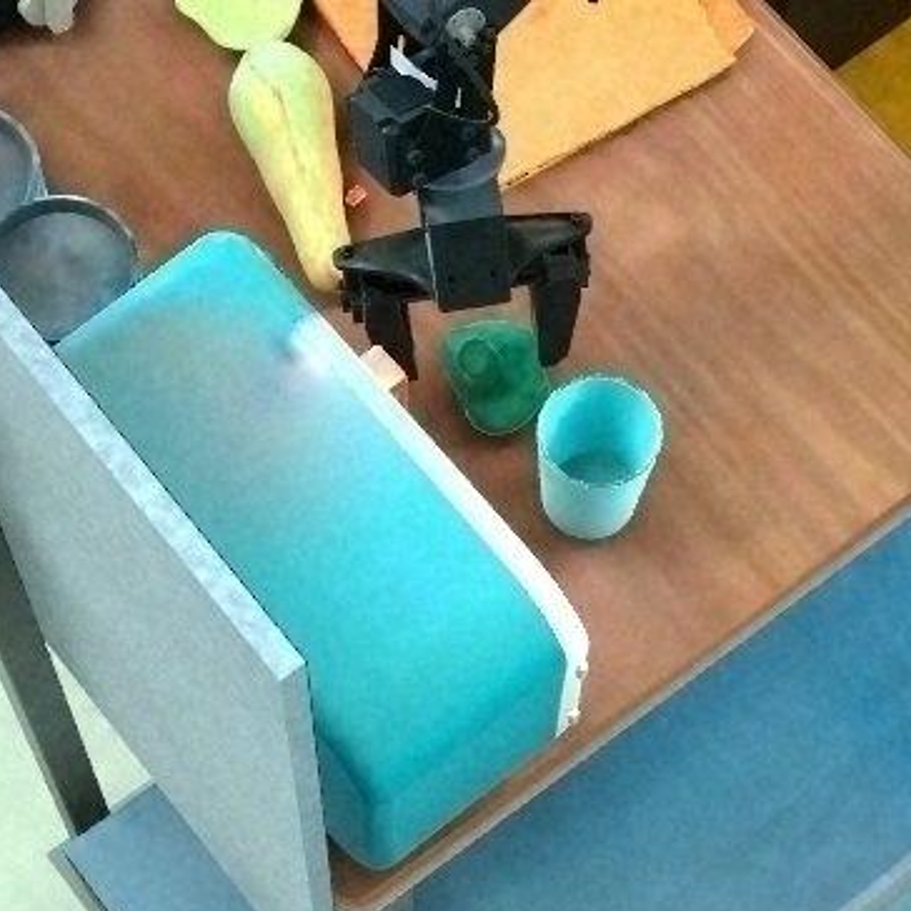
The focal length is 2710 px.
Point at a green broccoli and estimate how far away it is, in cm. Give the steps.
Pixel: (501, 404)
Endpoints: (479, 322), (515, 430)
Apparent size = √((515 - 479)² + (430 - 322)²) = 114 px
Physical size ≈ 4.8 cm
Distance from the camera = focal length × physical size / apparent size = 2710 × 4.8 / 114 = 114.1 cm
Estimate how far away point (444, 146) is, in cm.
100.8
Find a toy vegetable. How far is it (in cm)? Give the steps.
Pixel: (289, 83)
Endpoints: (250, 150), (332, 110)
Apparent size = √((332 - 250)² + (150 - 110)²) = 91 px
Physical size ≈ 4.0 cm
Distance from the camera = focal length × physical size / apparent size = 2710 × 4.0 / 91 = 119.1 cm
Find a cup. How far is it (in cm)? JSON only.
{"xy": [594, 434], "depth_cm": 114.0}
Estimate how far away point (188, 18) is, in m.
1.237
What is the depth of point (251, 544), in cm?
97.9
